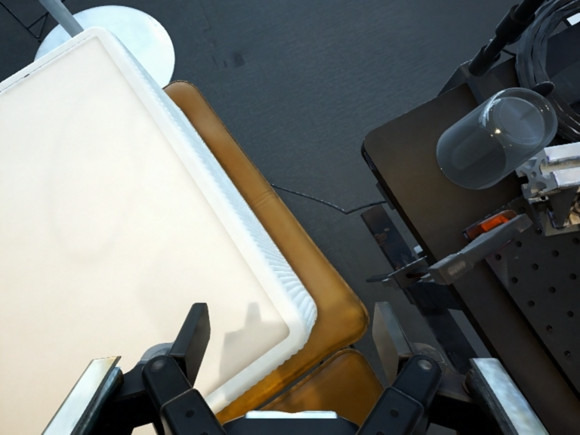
| the clear cylindrical container width, estimated (cm) | 6.5 |
